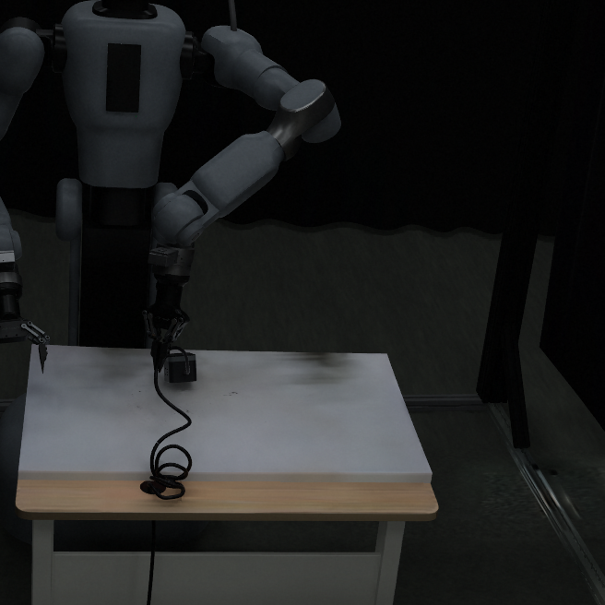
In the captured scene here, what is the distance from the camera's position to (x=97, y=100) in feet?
9.768

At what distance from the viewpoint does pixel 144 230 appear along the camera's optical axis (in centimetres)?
315.0

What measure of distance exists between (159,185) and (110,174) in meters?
0.146

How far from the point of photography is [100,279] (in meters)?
3.220

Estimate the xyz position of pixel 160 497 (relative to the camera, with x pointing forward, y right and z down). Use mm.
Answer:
(2596, -265, 362)

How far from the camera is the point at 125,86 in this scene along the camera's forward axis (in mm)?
2969

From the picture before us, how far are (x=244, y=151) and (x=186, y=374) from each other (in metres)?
0.496

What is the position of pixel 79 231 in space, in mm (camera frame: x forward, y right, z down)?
(3147, -501, -159)

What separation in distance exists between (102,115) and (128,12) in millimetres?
224

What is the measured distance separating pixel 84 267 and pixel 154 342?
51.7 cm

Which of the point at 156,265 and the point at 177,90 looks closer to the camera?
the point at 156,265

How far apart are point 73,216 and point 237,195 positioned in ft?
1.806

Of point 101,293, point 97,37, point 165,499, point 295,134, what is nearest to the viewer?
point 165,499

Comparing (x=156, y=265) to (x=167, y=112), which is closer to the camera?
(x=156, y=265)

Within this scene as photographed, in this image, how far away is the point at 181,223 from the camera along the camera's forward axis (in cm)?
267.9

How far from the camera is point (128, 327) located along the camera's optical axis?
10.868ft

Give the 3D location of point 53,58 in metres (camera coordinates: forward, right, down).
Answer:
(2.970, -0.529, -0.517)

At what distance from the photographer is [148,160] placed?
10.068ft

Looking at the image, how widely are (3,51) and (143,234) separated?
51.0 centimetres

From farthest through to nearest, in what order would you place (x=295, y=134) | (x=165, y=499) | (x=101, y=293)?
(x=101, y=293), (x=295, y=134), (x=165, y=499)

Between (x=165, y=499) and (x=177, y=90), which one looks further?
(x=177, y=90)

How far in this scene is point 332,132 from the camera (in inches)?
110.85

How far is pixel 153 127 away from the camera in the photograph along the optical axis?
3.027 metres
